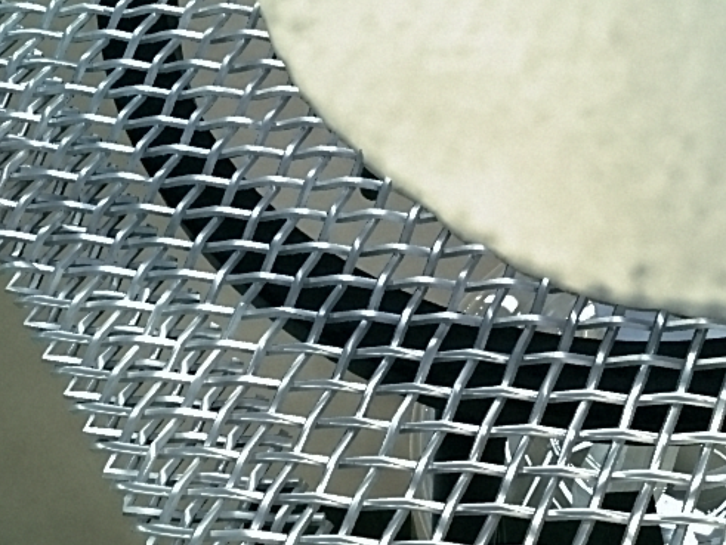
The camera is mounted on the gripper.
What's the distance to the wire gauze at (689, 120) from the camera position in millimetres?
86 mm, roughly.

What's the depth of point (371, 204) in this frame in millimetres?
It's 279 mm away.

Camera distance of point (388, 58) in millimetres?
It's about 92 mm away.

